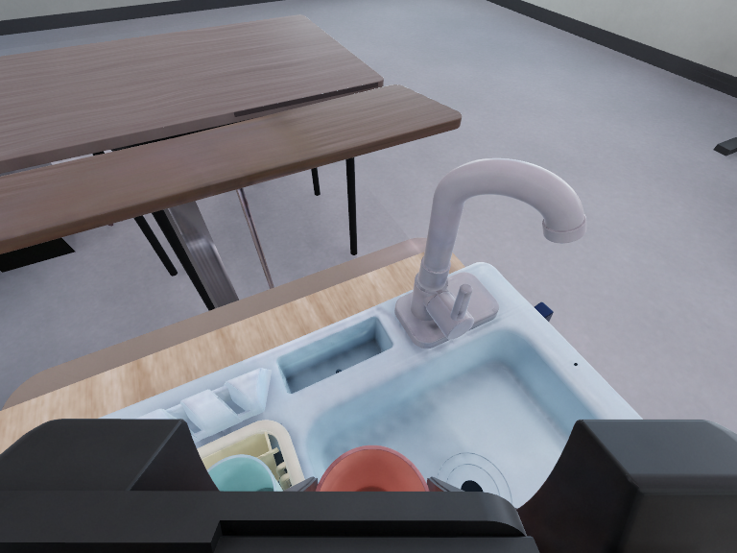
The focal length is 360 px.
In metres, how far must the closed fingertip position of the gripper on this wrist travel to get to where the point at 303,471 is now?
0.121

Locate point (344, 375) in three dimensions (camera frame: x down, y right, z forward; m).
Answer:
(0.079, -0.020, 0.289)

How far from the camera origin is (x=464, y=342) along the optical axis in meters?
0.312

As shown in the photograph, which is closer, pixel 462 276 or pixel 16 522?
pixel 16 522

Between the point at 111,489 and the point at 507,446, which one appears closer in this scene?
the point at 111,489

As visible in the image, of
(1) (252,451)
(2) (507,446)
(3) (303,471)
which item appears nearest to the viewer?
(3) (303,471)

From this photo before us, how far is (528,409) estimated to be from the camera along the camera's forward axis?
0.327 metres

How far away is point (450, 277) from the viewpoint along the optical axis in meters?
0.342

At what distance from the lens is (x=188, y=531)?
0.032 m

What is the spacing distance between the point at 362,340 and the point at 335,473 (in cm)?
20.1

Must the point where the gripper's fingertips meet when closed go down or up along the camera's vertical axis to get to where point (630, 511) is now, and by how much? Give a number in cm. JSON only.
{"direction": "up", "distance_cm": 5.8}

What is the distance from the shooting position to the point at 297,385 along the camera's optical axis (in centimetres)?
32.3

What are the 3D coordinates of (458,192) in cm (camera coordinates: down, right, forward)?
(-4.9, 5.2, 21.1)

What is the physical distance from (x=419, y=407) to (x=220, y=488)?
0.171 m

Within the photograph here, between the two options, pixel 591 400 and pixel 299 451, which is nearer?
pixel 299 451

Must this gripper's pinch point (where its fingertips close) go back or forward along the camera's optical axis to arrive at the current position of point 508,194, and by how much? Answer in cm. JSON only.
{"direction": "forward", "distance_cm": 5.7}

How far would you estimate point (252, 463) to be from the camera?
22.3 cm

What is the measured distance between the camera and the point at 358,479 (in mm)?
168

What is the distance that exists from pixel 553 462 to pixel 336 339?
207 millimetres

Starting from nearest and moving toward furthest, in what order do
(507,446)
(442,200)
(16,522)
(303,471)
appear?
(16,522) < (442,200) < (303,471) < (507,446)

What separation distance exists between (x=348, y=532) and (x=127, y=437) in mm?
30

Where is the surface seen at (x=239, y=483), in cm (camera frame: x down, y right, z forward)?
(13.9, -8.7, 24.3)

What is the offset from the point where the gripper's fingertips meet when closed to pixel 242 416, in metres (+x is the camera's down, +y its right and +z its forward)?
(0.019, -0.093, 0.121)

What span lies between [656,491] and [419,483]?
0.115 metres

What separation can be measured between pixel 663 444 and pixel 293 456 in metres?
0.241

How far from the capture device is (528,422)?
319mm

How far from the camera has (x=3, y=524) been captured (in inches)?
1.29
